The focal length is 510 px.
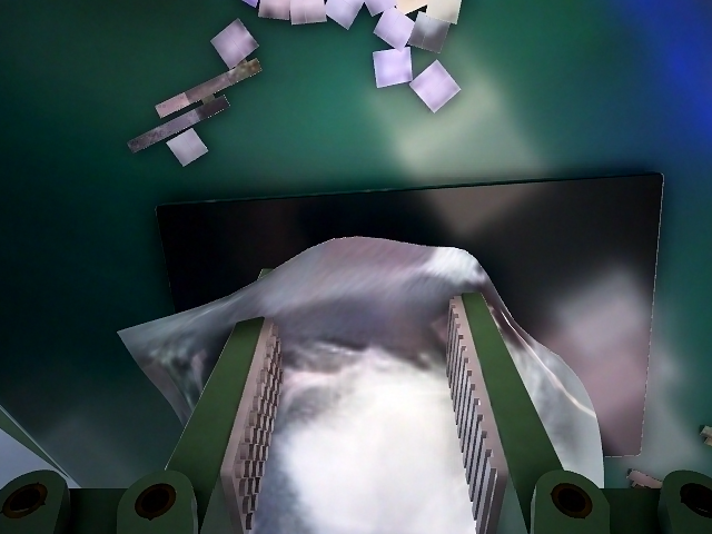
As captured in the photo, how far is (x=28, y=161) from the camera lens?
0.700 feet

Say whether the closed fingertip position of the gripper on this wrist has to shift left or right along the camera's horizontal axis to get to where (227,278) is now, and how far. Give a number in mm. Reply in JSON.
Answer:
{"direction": "left", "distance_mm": 56}

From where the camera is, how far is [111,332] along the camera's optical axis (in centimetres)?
23.2

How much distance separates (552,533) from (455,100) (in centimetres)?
15.6

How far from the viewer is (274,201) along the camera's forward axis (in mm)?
202

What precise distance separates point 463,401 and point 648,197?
125mm

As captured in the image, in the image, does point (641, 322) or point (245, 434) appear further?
point (641, 322)

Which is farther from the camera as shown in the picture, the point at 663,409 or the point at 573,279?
the point at 663,409

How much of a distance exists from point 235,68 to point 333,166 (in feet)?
0.168

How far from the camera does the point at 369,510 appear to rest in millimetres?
143

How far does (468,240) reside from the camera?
7.85 inches

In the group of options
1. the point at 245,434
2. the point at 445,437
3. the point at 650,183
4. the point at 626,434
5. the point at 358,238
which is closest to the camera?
the point at 245,434

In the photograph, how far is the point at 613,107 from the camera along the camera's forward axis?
18.8cm

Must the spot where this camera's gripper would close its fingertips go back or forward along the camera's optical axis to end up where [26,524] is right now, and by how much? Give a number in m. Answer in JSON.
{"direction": "back", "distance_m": 0.076}

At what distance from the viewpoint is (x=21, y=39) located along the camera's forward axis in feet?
0.656

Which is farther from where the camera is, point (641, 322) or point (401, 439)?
point (641, 322)

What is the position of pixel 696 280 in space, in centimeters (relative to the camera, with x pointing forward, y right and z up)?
(20.3, 13.7, -0.6)

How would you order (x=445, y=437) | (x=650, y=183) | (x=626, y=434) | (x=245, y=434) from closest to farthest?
(x=245, y=434) → (x=445, y=437) → (x=650, y=183) → (x=626, y=434)

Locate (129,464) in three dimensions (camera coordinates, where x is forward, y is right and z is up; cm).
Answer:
(25.2, -10.9, -9.5)

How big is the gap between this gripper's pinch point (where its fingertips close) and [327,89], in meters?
0.090

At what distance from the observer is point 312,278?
12.6 centimetres

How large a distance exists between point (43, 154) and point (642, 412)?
0.269 meters

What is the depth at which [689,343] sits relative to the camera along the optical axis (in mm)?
211

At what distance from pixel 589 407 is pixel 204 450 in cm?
10.5

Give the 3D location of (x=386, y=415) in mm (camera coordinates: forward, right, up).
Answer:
(145, 9, -42)

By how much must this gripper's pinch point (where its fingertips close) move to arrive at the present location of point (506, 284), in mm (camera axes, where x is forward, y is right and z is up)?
(50, 57, 4)

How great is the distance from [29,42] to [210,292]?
4.60 inches
